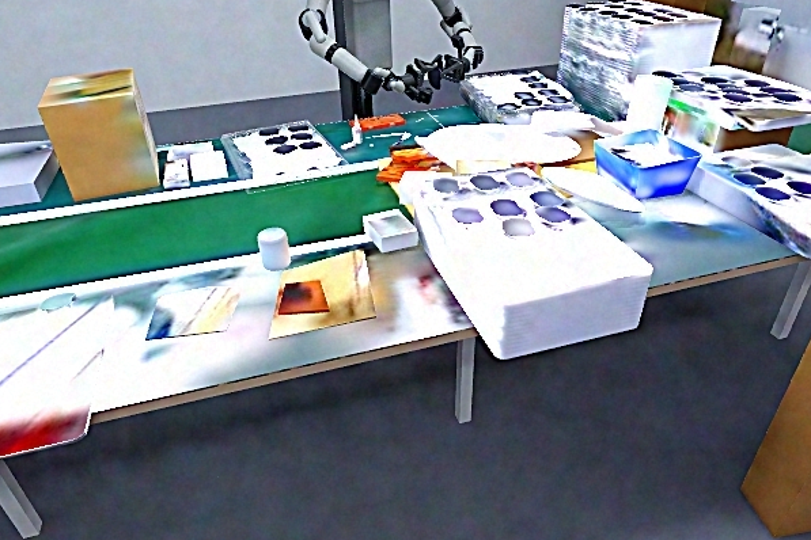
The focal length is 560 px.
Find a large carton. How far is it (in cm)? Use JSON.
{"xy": [99, 120], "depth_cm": 154.0}
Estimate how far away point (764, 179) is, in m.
1.425
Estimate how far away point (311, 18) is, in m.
1.777
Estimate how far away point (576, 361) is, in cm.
209.8
